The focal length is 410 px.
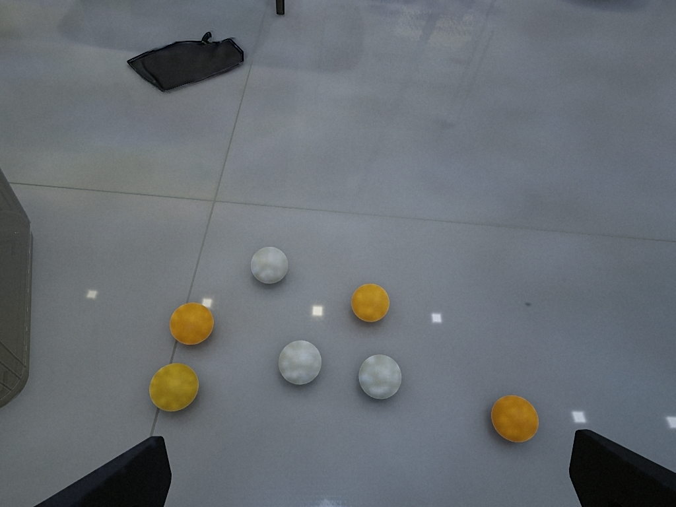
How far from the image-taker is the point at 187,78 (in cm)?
68.5

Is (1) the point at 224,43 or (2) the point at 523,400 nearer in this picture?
(2) the point at 523,400

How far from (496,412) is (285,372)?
0.20m

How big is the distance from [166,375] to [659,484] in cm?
35.0

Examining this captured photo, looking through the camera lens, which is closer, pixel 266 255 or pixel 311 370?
pixel 311 370

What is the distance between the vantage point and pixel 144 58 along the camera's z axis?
0.71 meters

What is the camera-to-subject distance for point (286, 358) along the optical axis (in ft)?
1.23

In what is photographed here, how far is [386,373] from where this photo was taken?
37.4 centimetres

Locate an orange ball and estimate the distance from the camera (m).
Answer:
[196, 328], 0.385 m

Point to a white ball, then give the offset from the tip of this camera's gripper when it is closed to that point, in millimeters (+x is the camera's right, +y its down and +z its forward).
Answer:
(378, 377), offset (30, 64, 271)

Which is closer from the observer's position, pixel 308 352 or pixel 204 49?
pixel 308 352

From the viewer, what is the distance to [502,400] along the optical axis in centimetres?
38.3

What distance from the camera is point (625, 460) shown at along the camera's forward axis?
8.0cm

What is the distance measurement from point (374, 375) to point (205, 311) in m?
0.17

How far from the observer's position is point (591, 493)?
9.2 centimetres

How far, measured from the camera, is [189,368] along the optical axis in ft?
1.20

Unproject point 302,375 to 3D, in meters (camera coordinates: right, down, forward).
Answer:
(-0.032, 0.111, 0.373)

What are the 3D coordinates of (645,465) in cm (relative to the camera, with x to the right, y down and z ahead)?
(5.8, 4.0, 7.8)
